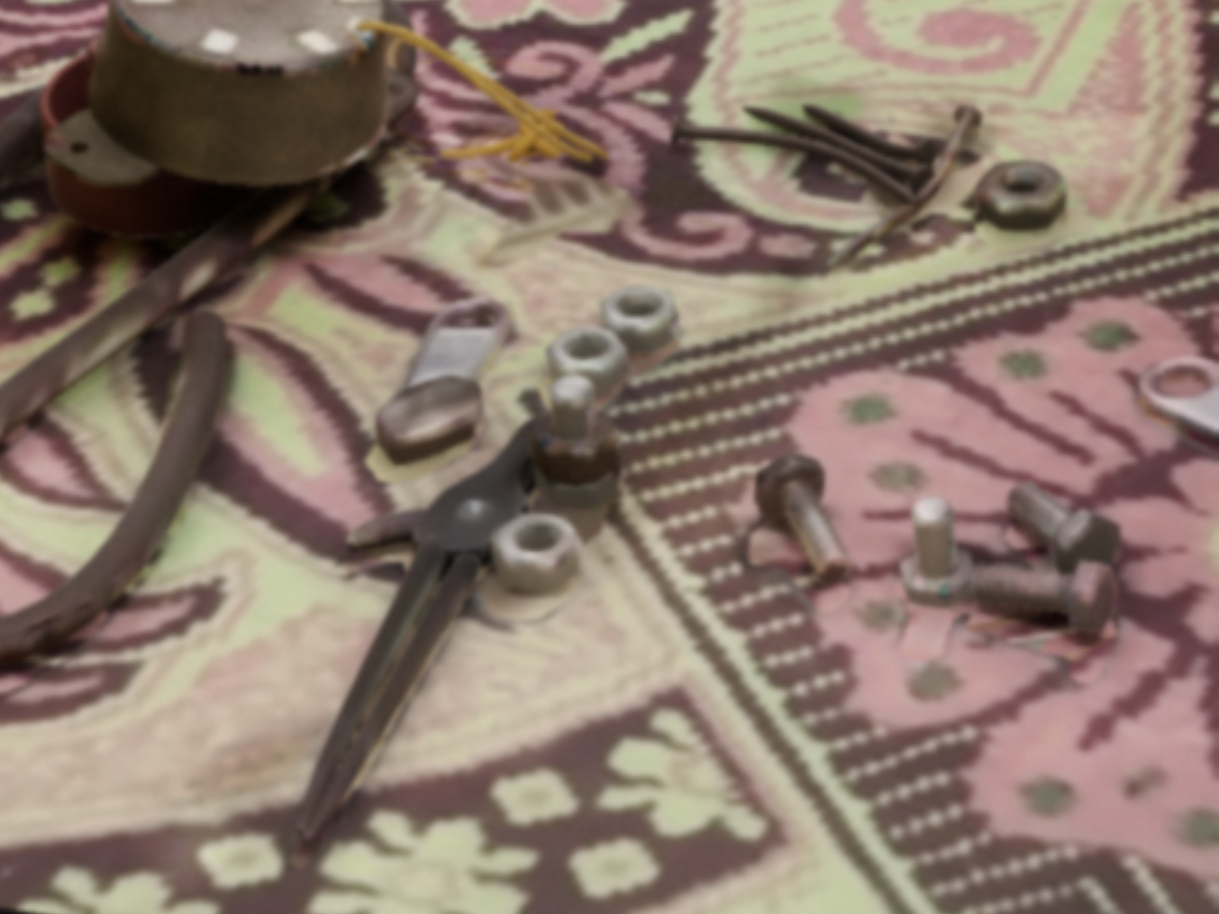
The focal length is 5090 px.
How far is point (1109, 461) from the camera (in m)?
0.814
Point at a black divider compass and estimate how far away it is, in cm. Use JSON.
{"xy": [495, 496], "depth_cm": 81.5}
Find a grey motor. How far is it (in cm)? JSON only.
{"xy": [285, 28], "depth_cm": 87.1}
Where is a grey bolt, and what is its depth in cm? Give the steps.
Position in the image: (1001, 585)
Edge pixels: (976, 567), (1113, 602)
Span in the image = √((1113 − 976)² + (602 − 567)²) = 141 px
Real span ≈ 2.2 cm
Distance = focal length × real span ÷ span in the image = 5090 × 2.2 ÷ 141 = 79.4 cm
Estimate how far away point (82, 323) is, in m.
0.878
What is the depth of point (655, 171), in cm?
89.9
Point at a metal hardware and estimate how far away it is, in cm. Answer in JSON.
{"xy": [417, 425], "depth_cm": 83.1}
